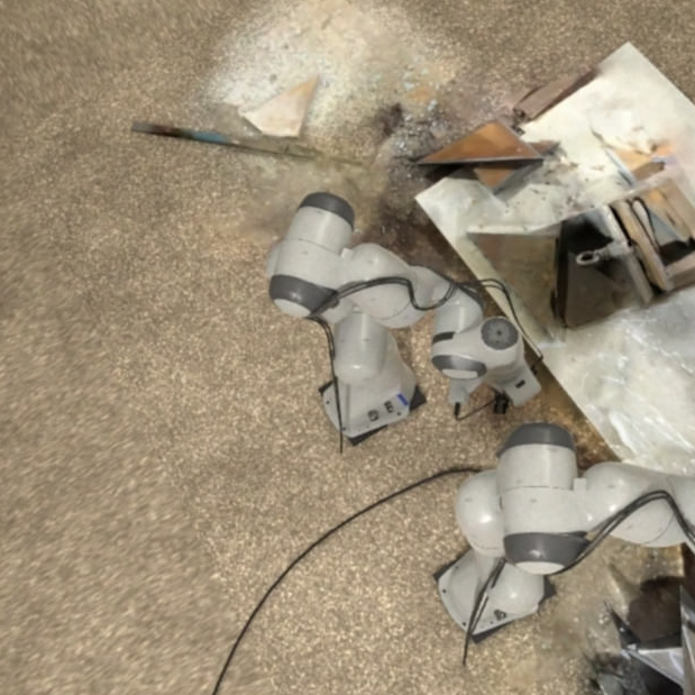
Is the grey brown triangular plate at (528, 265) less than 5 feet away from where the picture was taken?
no
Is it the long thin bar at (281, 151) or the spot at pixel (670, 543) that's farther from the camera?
the long thin bar at (281, 151)
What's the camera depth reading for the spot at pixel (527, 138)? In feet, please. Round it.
roughly 7 feet
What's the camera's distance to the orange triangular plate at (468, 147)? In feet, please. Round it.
roughly 8 feet
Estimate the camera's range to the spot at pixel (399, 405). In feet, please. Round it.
roughly 7 feet
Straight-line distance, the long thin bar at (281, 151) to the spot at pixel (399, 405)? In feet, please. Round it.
roughly 3 feet
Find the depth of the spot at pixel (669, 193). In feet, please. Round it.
roughly 7 feet
